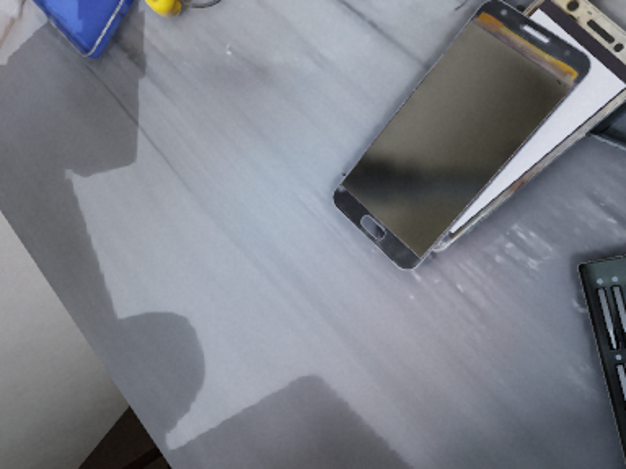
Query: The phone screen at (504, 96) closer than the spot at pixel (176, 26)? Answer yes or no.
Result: yes
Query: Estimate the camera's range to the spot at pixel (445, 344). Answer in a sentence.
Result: Seen from the camera, the spot at pixel (445, 344) lies at a depth of 27.2 centimeters.
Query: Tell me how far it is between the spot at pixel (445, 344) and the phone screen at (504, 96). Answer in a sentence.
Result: The vector from the spot at pixel (445, 344) to the phone screen at (504, 96) has a length of 13.4 centimeters.
